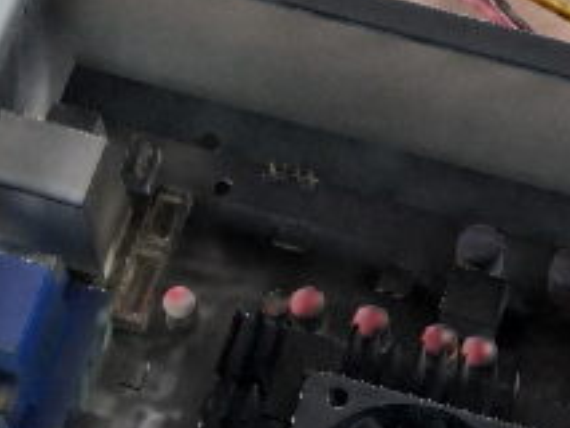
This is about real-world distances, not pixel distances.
Between the spot at (250, 402) and the spot at (279, 252), the distance is 3.9 centimeters.
The spot at (279, 252) lies at roughly 42.7 centimeters from the camera.
Measured in 3D, the distance from the spot at (22, 169) to the spot at (317, 132) is 6.6 centimeters.
The estimated depth of the spot at (250, 402) from the camera is 39.8 centimeters.
From where the picture was taken, the spot at (381, 68) is about 41.0 centimeters away.
A string stretched from the spot at (480, 212) to the spot at (180, 359) would measure 6.3 centimeters.
The z-distance from the camera to the spot at (22, 169) is 40.2 centimeters.
